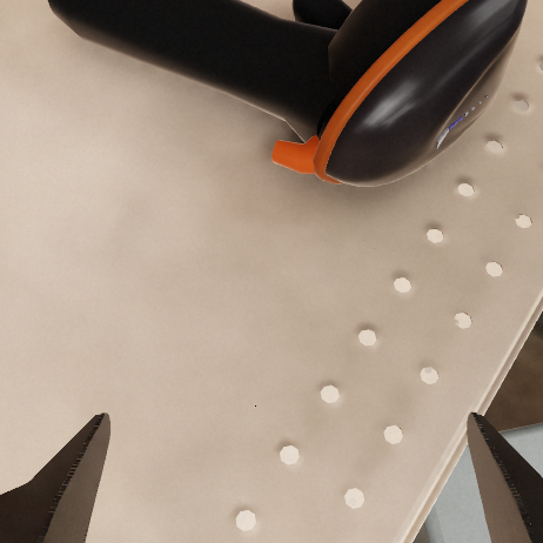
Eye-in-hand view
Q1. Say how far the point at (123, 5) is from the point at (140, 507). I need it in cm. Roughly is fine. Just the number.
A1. 19

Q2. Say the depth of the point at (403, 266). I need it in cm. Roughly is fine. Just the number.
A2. 26

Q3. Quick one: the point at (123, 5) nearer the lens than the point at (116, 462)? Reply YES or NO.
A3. NO

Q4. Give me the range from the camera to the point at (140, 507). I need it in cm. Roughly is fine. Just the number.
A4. 22

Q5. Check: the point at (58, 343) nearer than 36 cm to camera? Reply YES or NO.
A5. YES

